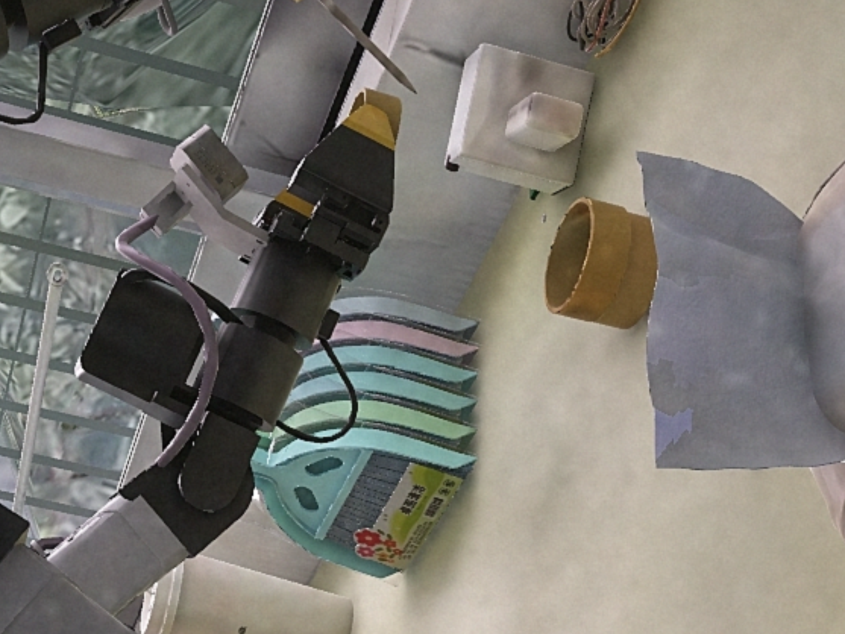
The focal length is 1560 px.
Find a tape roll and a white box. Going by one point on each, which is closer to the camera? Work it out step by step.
Tape roll: pixel (571, 278), depth ≈ 93.8 cm
White box: pixel (515, 143), depth ≈ 104.9 cm
Compare the depths: 93.8 < 104.9
Closer: tape roll
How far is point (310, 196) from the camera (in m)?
0.927
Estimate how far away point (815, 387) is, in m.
0.547
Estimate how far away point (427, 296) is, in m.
1.273
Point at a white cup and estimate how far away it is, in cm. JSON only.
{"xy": [323, 628], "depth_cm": 140.0}
